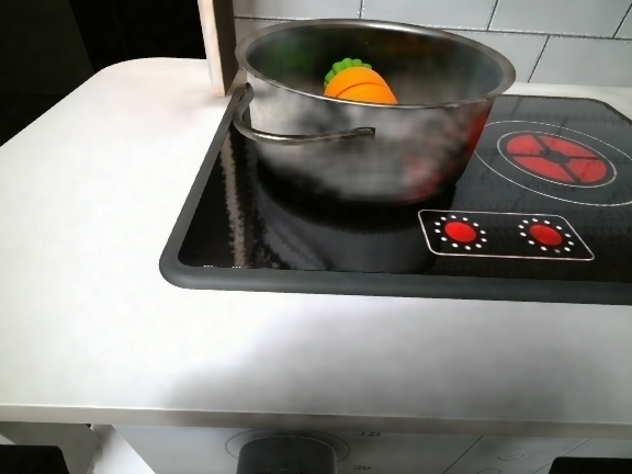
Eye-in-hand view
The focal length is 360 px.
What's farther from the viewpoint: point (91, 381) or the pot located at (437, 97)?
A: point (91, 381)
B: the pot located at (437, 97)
B

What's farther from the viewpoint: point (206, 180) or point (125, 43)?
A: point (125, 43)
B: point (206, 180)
A

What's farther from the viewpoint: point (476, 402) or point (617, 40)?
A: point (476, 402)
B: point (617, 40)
B

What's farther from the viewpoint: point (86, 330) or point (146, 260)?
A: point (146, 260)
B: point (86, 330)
A

